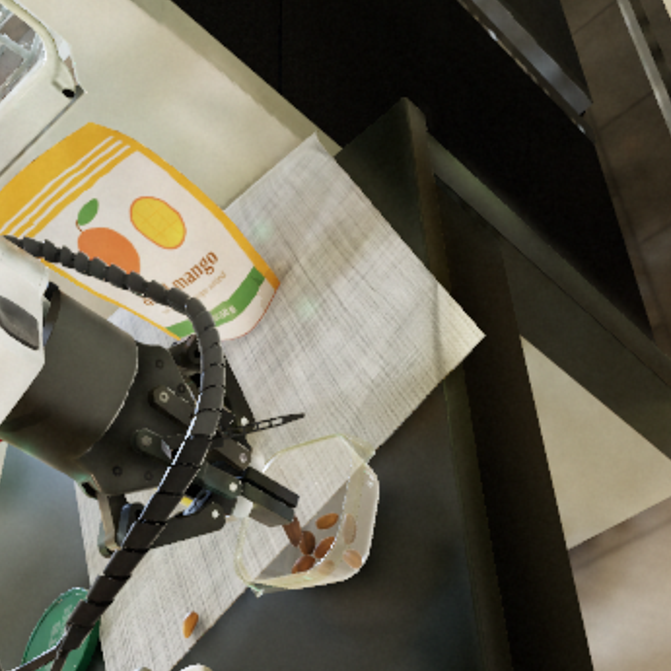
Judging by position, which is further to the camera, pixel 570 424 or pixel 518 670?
pixel 570 424

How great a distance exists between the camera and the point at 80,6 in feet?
3.02

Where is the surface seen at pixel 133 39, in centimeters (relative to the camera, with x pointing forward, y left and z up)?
(94.1, 16.5, 24.2)

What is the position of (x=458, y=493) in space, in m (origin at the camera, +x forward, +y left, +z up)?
(0.583, -0.064, -0.082)

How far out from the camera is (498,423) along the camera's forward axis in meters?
0.69

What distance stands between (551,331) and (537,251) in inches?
2.82

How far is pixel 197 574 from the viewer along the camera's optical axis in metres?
0.72

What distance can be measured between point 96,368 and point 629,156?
1.47 meters

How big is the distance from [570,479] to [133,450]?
2.980 ft

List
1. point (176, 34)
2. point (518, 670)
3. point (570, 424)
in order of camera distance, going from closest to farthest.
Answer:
point (518, 670) < point (176, 34) < point (570, 424)

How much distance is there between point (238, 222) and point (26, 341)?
0.51m

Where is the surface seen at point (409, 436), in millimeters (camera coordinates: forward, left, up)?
(636, -42, -57)

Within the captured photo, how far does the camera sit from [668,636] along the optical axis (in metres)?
1.31

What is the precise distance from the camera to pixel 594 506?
1.40m

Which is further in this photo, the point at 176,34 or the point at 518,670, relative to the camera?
the point at 176,34

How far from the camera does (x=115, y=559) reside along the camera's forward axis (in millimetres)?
508

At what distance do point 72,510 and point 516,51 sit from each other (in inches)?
46.38

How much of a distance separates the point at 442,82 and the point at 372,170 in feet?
2.12

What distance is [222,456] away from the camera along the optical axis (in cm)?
58.0

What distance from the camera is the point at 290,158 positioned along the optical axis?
0.96 meters

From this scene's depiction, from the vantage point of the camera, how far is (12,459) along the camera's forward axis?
1.04m

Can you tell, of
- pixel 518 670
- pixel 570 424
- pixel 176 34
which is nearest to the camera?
pixel 518 670
